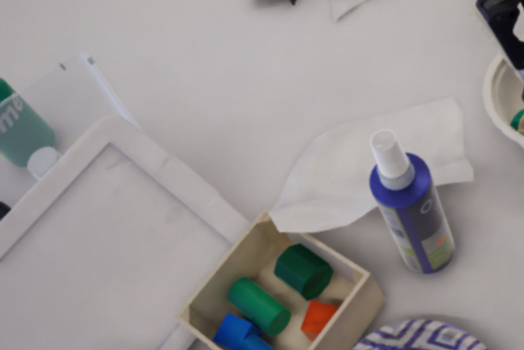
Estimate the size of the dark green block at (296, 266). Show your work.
Actual size ≈ 5.3 cm
Endpoints: (281, 254), (325, 288)
Apparent size = √((325 - 281)² + (288 - 254)²) = 56 px
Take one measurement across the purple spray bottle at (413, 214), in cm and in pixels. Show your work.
Actual size ≈ 4.9 cm
Endpoints: (387, 226), (440, 204)
Apparent size = √((440 - 387)² + (226 - 204)²) = 57 px
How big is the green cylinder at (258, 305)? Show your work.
Actual size ≈ 6.5 cm
Endpoints: (232, 285), (285, 327)
Apparent size = √((285 - 232)² + (327 - 285)²) = 68 px
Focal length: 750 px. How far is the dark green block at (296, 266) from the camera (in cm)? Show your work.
Distance = focal length × actual size / apparent size = 750 × 5.3 / 56 = 71.0 cm
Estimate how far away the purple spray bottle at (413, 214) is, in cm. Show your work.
Distance = focal length × actual size / apparent size = 750 × 4.9 / 57 = 64.5 cm
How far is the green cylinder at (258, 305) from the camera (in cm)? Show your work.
Distance = focal length × actual size / apparent size = 750 × 6.5 / 68 = 71.7 cm
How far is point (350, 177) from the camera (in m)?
0.782
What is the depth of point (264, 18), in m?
0.948
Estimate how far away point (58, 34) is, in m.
1.036
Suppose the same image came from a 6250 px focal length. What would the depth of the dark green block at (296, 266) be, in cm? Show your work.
Distance = focal length × actual size / apparent size = 6250 × 5.3 / 56 = 591.5 cm
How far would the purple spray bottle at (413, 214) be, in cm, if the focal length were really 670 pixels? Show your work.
Distance = focal length × actual size / apparent size = 670 × 4.9 / 57 = 57.6 cm
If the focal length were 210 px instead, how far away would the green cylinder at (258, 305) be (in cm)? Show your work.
Distance = focal length × actual size / apparent size = 210 × 6.5 / 68 = 20.1 cm
